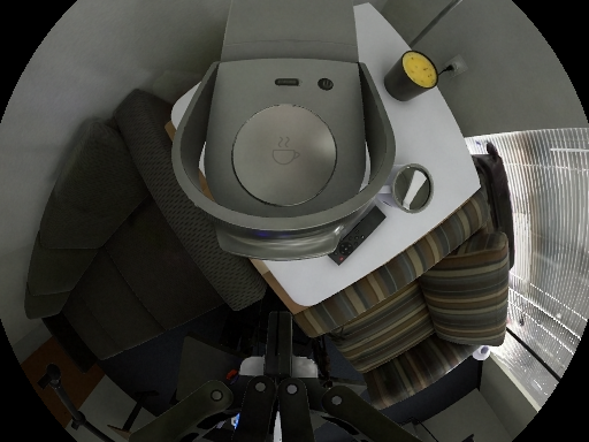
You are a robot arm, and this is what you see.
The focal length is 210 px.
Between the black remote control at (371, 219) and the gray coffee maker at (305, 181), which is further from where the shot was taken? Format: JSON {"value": "black remote control"}
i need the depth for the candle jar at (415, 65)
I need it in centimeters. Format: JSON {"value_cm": 29.2}
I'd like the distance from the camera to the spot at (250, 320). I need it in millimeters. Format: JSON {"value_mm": 1291}
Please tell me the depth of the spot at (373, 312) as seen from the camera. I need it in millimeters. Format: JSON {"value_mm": 780}
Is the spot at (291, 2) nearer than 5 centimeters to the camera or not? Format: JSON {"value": false}
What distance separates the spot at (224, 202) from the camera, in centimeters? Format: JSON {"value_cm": 12.0}
